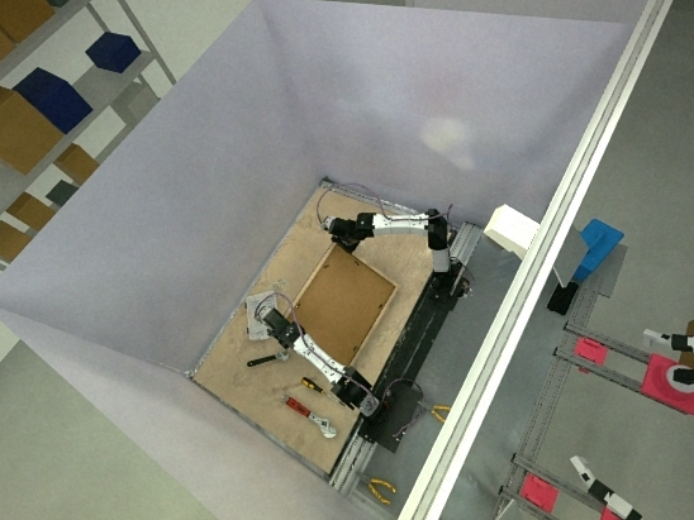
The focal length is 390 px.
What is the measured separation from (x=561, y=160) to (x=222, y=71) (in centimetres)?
111.2

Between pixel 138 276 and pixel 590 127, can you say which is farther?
pixel 138 276

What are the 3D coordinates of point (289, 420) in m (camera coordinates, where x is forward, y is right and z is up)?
(1.504, -0.225, -0.626)

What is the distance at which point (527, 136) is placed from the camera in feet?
4.093

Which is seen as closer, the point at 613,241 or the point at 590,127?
the point at 590,127

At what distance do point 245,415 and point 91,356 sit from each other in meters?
0.701

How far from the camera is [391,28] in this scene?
113.3 centimetres

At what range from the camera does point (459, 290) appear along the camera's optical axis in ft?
5.474

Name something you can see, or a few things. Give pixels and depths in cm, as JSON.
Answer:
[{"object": "phone", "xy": [560, 295], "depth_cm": 155.1}, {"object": "red handled adjustable wrench", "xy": [295, 405], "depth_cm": 150.5}]

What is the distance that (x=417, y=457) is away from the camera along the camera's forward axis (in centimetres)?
138.1

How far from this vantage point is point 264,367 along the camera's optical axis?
1618 mm

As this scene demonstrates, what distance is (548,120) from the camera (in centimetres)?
117.0

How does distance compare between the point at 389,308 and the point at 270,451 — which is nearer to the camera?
the point at 270,451

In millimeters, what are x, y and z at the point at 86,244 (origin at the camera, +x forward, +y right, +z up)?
(1040, -724, 43)

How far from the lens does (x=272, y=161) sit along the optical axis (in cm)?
163.2

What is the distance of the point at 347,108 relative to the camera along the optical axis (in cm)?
149.9

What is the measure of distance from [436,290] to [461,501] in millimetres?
748

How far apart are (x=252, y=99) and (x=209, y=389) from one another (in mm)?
1176
